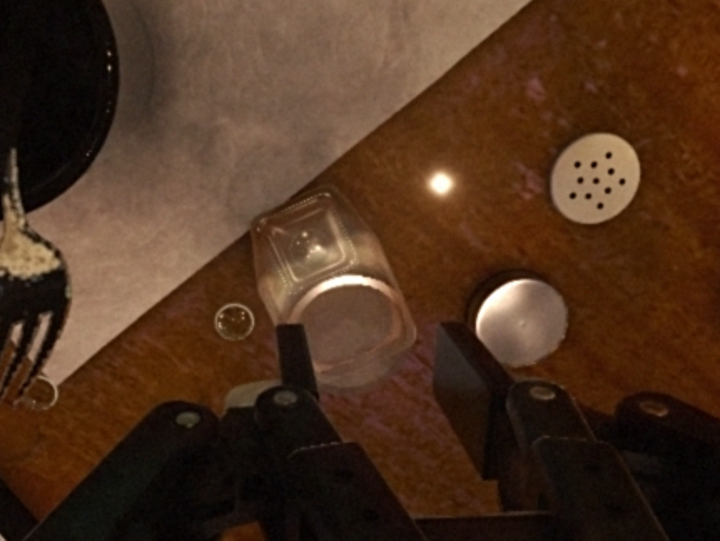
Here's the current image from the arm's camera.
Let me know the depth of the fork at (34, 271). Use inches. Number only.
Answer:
6.1
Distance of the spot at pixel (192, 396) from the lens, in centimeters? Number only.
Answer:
29.8
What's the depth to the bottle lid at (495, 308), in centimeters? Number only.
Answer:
29.8
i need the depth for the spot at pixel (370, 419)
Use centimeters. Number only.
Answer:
31.9
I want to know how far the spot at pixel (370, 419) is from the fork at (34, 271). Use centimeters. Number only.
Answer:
19.8
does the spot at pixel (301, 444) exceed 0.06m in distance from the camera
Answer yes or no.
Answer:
yes
